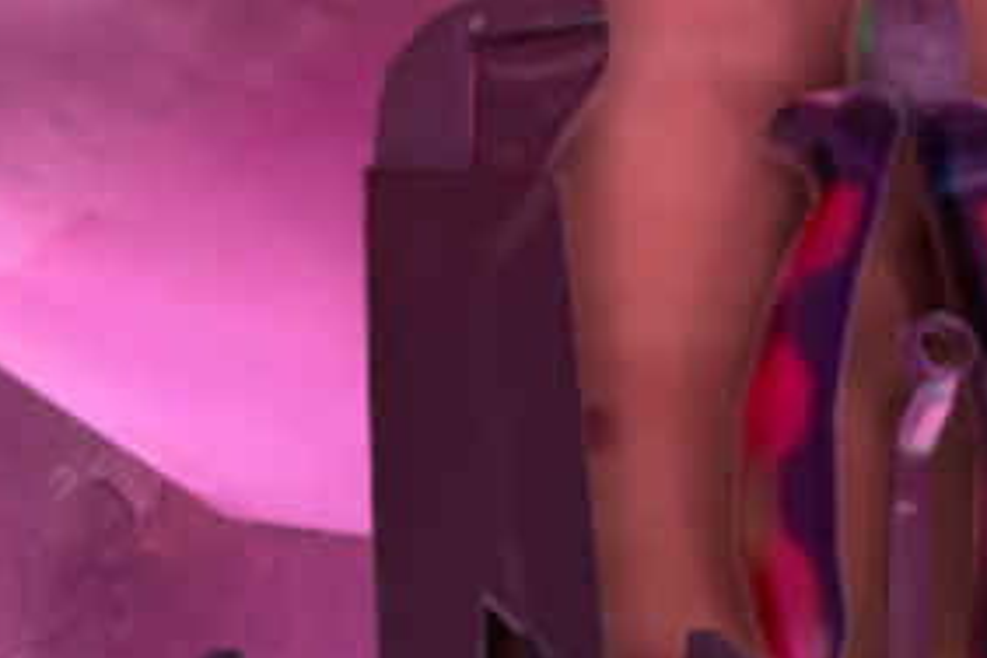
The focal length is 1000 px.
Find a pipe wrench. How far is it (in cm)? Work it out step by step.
Pixel: (453, 236)
Endpoints: (375, 582), (598, 575)
Size in pixels = √((598 − 375)² + (582 − 575)²) = 223 px
Real size ≈ 3.7 cm
Distance from the camera = focal length × real size ÷ size in pixels = 1000 × 3.7 ÷ 223 = 16.6 cm
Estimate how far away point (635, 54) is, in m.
0.215
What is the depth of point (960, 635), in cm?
17.6
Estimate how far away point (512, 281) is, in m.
0.180
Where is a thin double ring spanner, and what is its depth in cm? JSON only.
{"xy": [929, 390], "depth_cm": 17.7}
